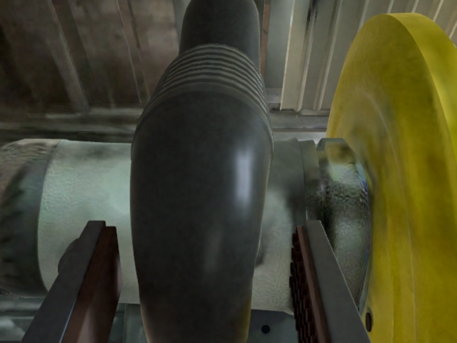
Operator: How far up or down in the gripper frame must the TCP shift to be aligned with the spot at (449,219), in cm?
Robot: 2.5 down
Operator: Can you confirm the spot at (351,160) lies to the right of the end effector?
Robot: Yes
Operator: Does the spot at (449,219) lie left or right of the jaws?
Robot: right
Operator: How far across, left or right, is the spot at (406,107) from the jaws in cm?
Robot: 8.8 right
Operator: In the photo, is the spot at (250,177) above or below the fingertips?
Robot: Above
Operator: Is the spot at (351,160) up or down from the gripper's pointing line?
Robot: down
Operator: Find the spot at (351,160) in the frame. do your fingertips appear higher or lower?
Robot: Lower
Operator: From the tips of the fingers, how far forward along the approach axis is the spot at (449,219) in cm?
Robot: 5.2
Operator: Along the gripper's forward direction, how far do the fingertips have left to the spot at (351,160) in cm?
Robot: 15.7
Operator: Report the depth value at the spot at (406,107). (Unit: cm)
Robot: 24.5
